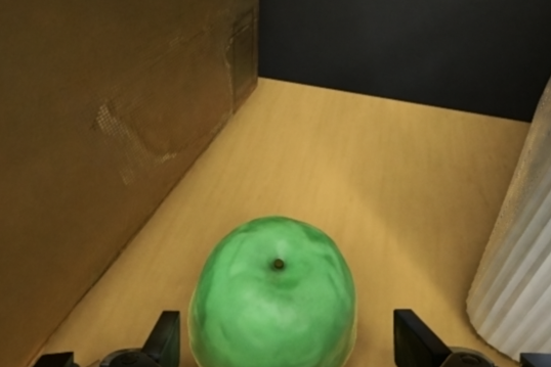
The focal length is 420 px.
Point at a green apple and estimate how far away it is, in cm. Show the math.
Pixel: (288, 296)
Endpoints: (188, 311), (357, 311)
Size in the image = 357 − 188 = 169 px
Real size ≈ 7.3 cm
Depth = focal length × real size / size in the image = 420 × 7.3 / 169 = 18.1 cm
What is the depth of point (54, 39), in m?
0.17
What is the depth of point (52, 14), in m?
0.16
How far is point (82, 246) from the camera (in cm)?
22.2
